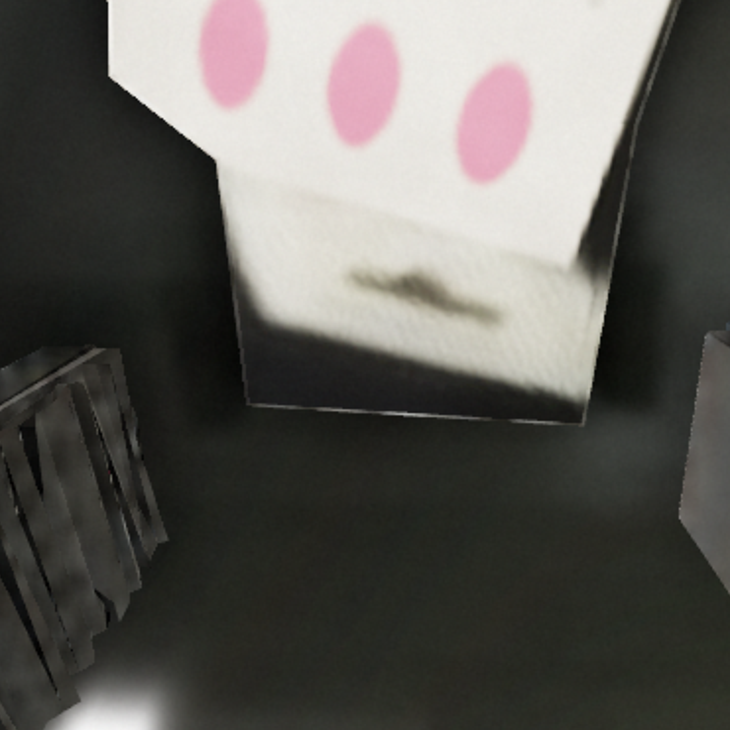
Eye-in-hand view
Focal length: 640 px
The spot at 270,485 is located four centimetres from the end effector's fingertips.
